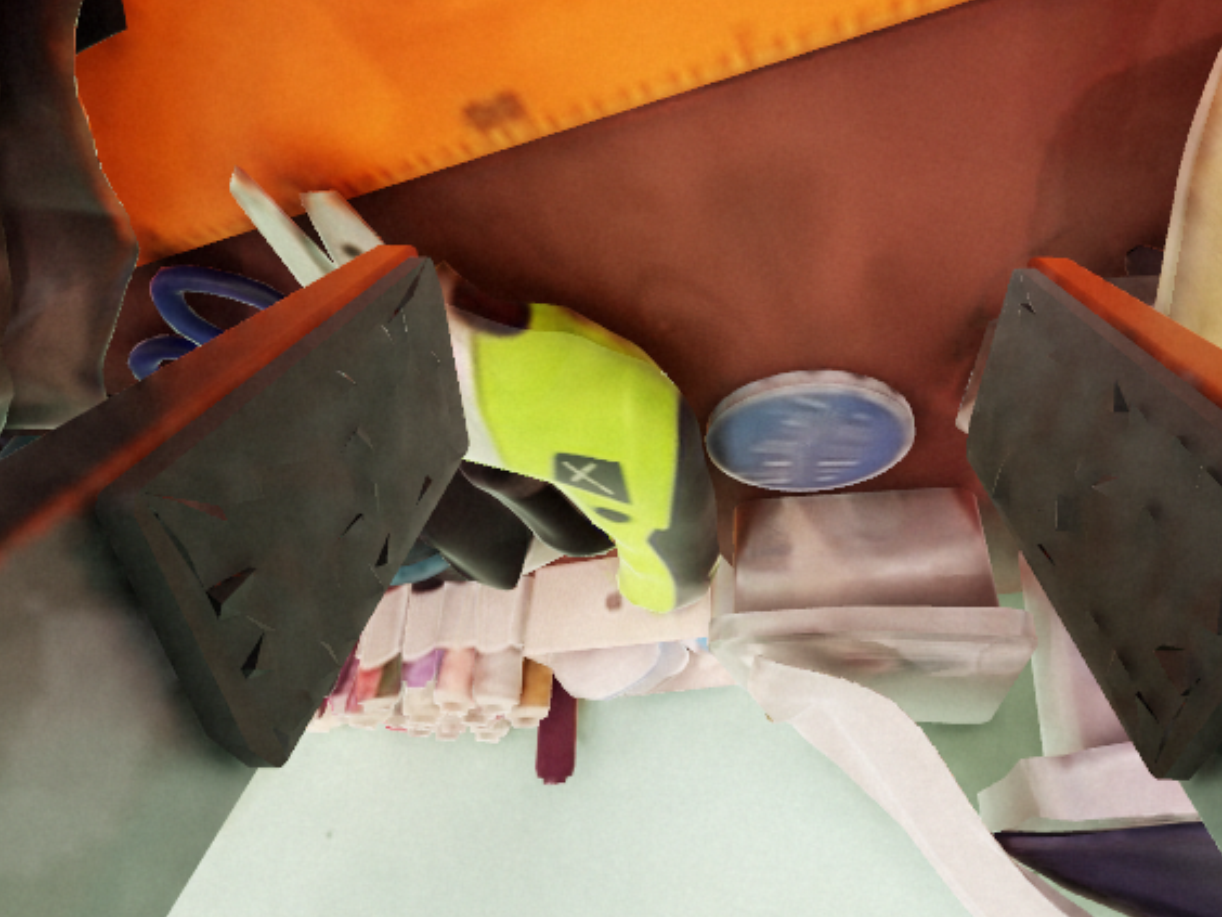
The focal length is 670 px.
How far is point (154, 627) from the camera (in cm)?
3.8
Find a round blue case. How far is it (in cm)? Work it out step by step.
Location: (811, 410)
Edges: (706, 431), (913, 431)
Size in the image = 913 − 706 = 207 px
Physical size ≈ 7.0 cm
Depth = focal length × physical size ÷ size in the image = 670 × 7.0 ÷ 207 = 22.7 cm
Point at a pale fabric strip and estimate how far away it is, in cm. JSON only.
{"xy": [926, 798], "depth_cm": 21.8}
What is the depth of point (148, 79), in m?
0.125
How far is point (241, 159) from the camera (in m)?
0.140
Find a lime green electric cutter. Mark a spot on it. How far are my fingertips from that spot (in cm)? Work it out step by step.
Where the fingertips would meet: pixel (720, 358), depth ≈ 7.8 cm
Lime green electric cutter: pixel (596, 408), depth ≈ 17.8 cm
Ahead = object depth − fingertip depth = 17.8 − 7.8 = 10.0 cm
Right of the fingertips ≈ -3.1 cm
Down from the fingertips ≈ -0.1 cm
Straight-line distance = √(ahead² + right² + down²) = √(10.0² + (-3.1)² + (-0.1)²) = 10.5 cm
